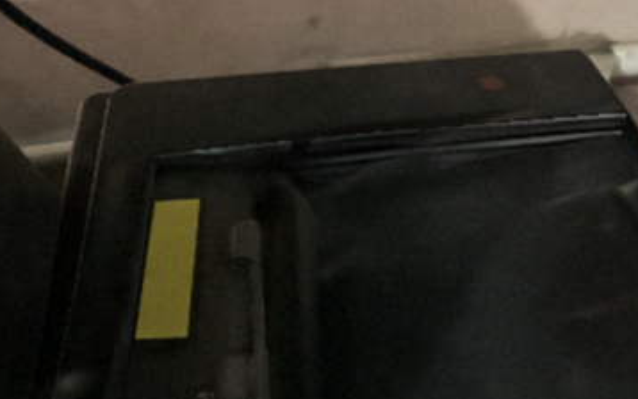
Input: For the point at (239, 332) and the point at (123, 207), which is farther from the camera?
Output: The point at (123, 207)
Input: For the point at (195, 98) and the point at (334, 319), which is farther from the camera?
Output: The point at (195, 98)
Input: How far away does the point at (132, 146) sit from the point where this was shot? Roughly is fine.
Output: About 28 cm
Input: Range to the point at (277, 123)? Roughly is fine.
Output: About 28 cm
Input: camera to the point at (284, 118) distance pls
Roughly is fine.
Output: About 28 cm
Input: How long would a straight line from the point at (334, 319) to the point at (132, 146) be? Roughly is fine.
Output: About 12 cm
